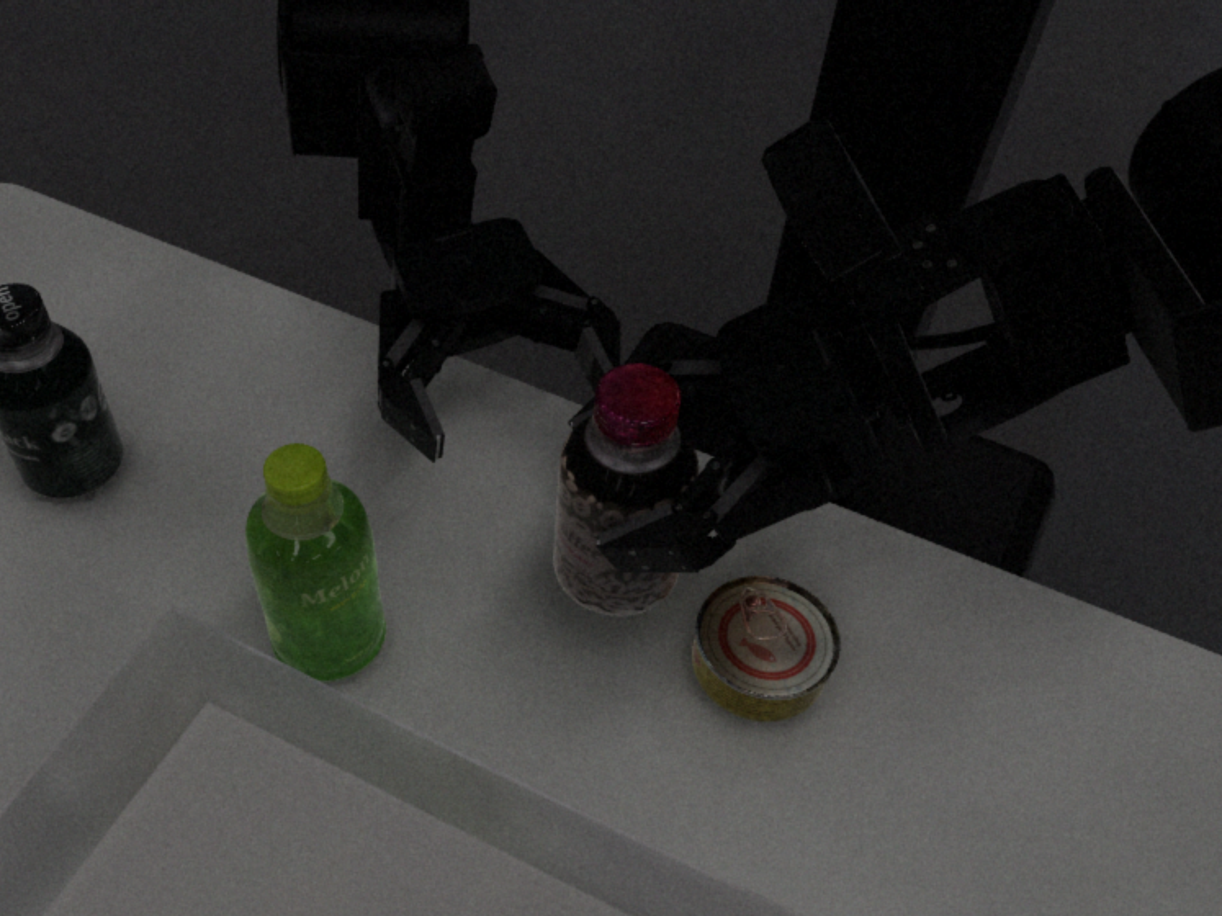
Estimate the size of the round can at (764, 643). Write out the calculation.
True size ≈ 8.3 cm
Edges: (730, 713), (794, 583)
Apparent size = √((794 − 730)² + (713 − 583)²) = 145 px
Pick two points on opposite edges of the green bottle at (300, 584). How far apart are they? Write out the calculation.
True size ≈ 6.2 cm
Edges: (257, 591), (377, 573)
Apparent size = √((377 − 257)² + (591 − 573)²) = 121 px
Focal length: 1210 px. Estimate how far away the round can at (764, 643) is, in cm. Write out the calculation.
Depth = focal length × true size / apparent size = 1210 × 8.3 / 145 = 69.3 cm
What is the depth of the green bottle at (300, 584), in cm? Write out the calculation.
Depth = focal length × true size / apparent size = 1210 × 6.2 / 121 = 62.0 cm
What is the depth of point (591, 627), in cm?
69.9
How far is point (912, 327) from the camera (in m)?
1.152
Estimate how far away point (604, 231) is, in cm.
213.0
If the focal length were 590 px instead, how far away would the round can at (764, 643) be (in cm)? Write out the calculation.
Depth = focal length × true size / apparent size = 590 × 8.3 / 145 = 33.8 cm
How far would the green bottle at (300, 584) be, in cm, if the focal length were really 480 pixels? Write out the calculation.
Depth = focal length × true size / apparent size = 480 × 6.2 / 121 = 24.6 cm
